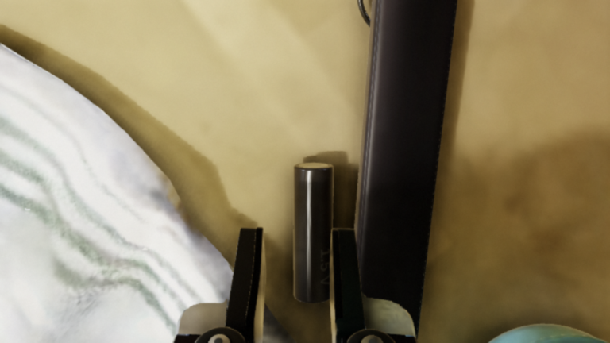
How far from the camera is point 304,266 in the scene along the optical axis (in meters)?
0.183

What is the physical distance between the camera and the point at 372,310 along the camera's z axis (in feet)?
0.419

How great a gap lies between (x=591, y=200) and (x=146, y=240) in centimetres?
16.8

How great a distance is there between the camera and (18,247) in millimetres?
169

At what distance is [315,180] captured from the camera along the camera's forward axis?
17.7cm

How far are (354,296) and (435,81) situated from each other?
0.078m

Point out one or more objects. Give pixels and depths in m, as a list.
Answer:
- battery (306, 210): 0.179 m

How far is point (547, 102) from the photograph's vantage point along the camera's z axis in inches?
7.64

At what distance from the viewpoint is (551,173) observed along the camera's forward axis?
199mm

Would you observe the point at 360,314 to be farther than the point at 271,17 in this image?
No

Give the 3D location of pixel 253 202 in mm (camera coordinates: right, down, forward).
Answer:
(-19, 12, 191)

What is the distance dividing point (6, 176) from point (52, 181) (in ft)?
0.065

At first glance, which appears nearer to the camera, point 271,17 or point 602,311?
point 271,17

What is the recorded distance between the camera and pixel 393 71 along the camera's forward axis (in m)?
0.166

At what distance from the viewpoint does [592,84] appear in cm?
19.4

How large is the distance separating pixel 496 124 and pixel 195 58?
0.113 meters

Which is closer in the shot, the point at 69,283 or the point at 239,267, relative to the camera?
the point at 239,267

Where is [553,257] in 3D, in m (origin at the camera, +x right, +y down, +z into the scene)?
(0.098, 0.034, 0.205)
